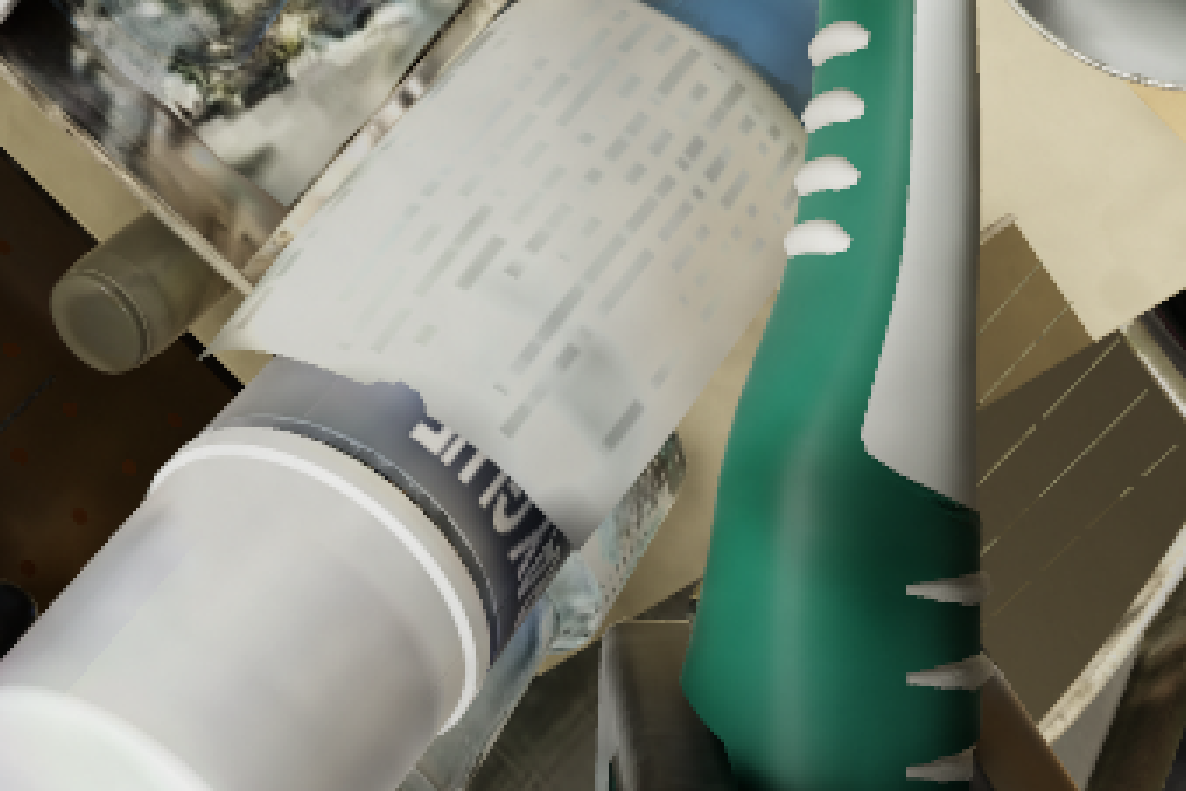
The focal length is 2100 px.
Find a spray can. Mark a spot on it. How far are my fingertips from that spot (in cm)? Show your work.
Where the fingertips would meet: pixel (778, 732), depth ≈ 16.9 cm
Spray can: pixel (484, 372), depth ≈ 36.7 cm
Forward = object depth - fingertip depth = 36.7 - 16.9 = 19.8 cm
Right of the fingertips ≈ -2.5 cm
Down from the fingertips ≈ -2.9 cm
Total distance = sqrt(forward^2 + right^2 + down^2) = sqrt(19.8^2 + (-2.5)^2 + (-2.9)^2) = 20.2 cm
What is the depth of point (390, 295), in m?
0.38
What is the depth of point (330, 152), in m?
0.56
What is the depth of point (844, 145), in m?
0.14
